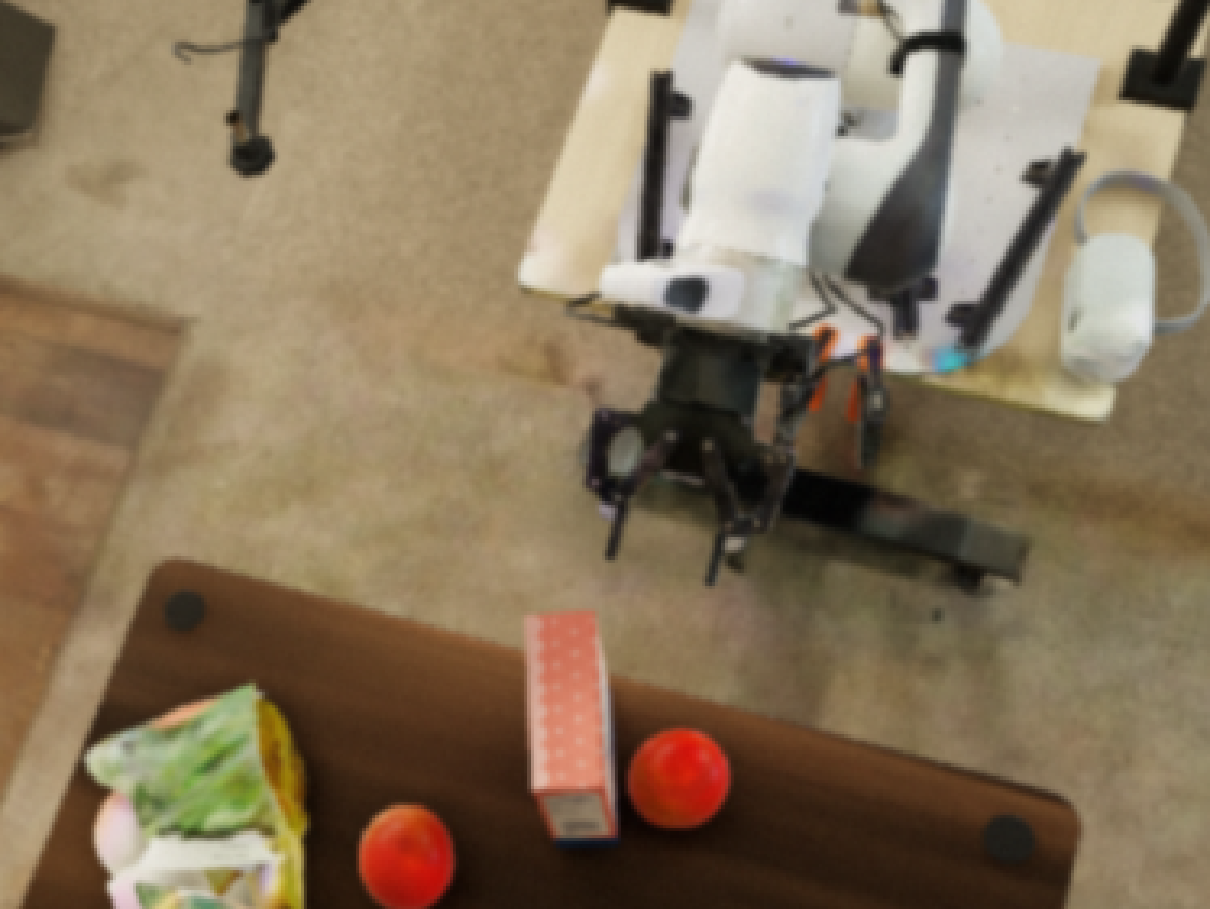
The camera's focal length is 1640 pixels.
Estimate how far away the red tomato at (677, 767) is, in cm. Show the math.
Actual size ≈ 5.7 cm
Endpoints: (677, 728), (677, 827)
Apparent size = 827 - 728 = 99 px
Depth = focal length × actual size / apparent size = 1640 × 5.7 / 99 = 94.4 cm
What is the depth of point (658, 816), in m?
0.958
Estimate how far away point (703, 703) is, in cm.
101.0
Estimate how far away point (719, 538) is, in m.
1.128
